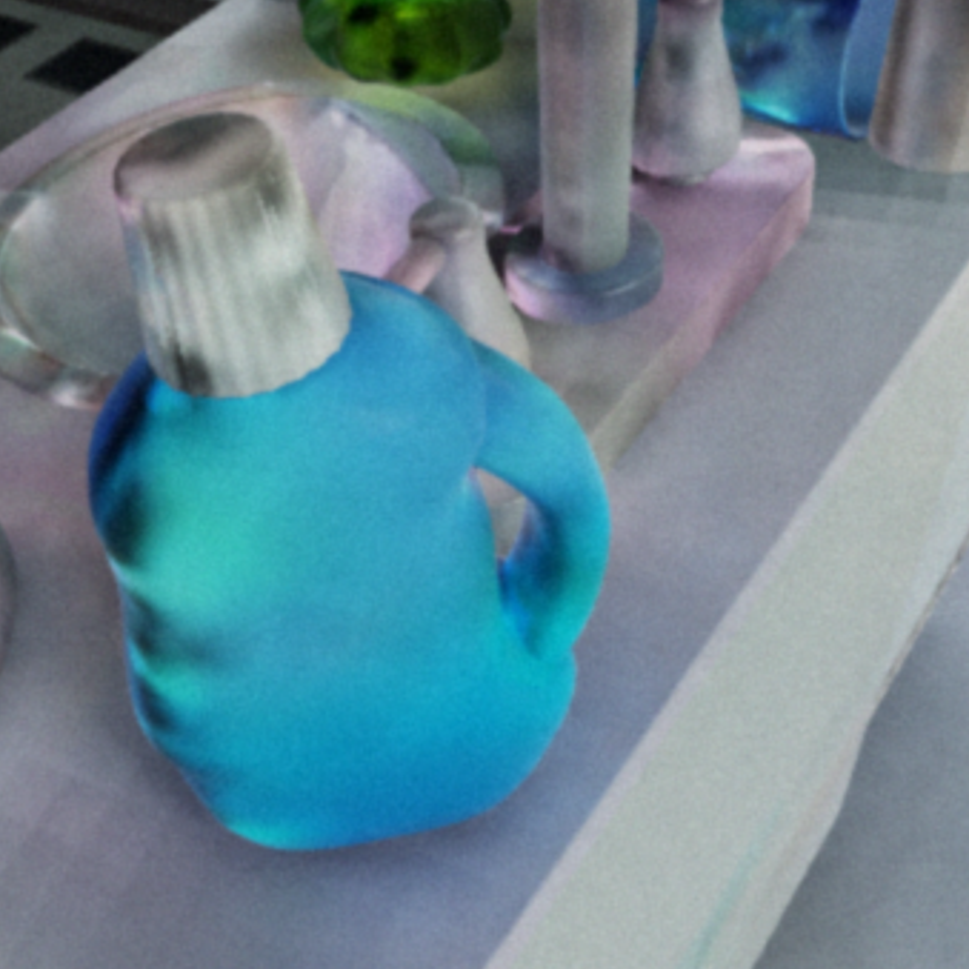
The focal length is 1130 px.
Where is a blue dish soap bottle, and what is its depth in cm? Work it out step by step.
Location: (250, 593)
Opposite edges: (120, 607), (608, 500)
Span in pixels = √((608 - 120)² + (607 - 500)²) = 500 px
Real span ≈ 6.7 cm
Distance = focal length × real span / span in pixels = 1130 × 6.7 / 500 = 15.1 cm
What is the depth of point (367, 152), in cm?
38.6
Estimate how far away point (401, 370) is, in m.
0.133
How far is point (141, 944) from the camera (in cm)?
19.8
